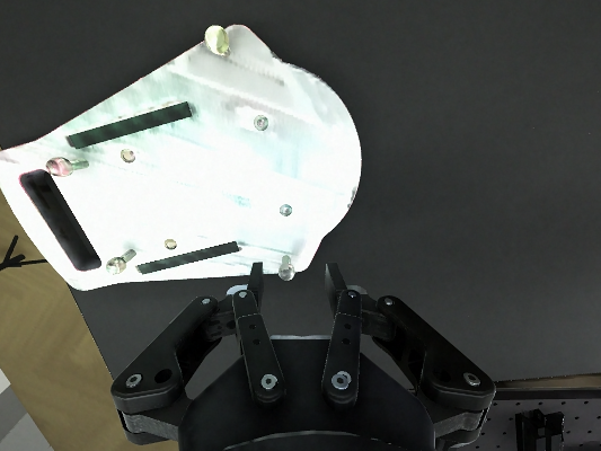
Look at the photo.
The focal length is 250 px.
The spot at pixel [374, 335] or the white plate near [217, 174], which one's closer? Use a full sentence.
Between the spot at pixel [374, 335] and the white plate near [217, 174], the nearer to the camera turns out to be the spot at pixel [374, 335].
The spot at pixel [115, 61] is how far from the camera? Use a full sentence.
The camera depth at the spot at pixel [115, 61] is 7.0 inches.
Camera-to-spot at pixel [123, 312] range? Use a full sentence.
From where the picture was taken, the spot at pixel [123, 312] is about 10.0 inches away.
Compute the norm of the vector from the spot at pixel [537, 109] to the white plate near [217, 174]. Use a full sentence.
The distance of the spot at pixel [537, 109] from the white plate near [217, 174] is about 10.4 inches.
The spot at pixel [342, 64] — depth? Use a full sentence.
The camera depth at the spot at pixel [342, 64] is 7.5 inches.
